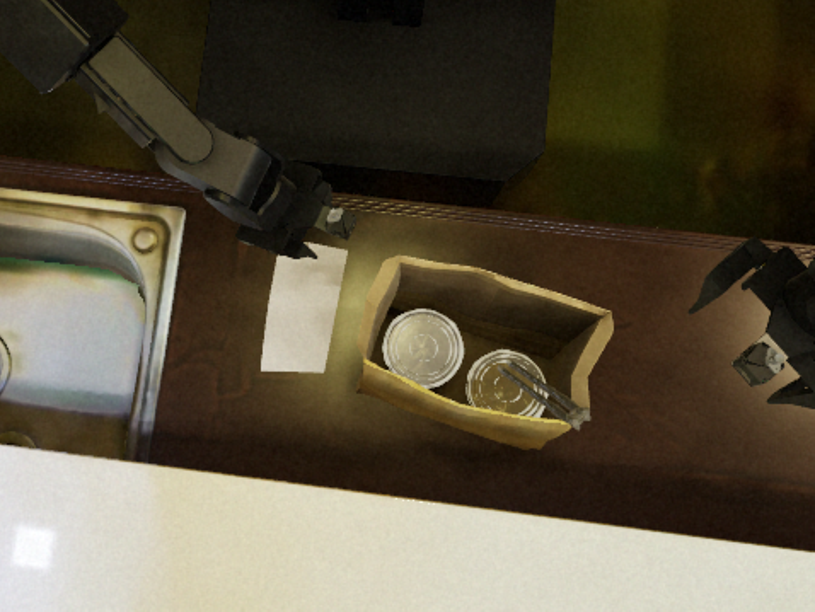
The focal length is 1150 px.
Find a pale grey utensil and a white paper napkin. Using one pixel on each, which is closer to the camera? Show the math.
Pale grey utensil: at (577, 418), depth ~ 105.0 cm
White paper napkin: at (290, 306), depth ~ 139.3 cm
Depths: 105.0 < 139.3
Closer: pale grey utensil
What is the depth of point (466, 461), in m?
1.35
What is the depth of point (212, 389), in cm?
138.1
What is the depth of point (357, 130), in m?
1.98
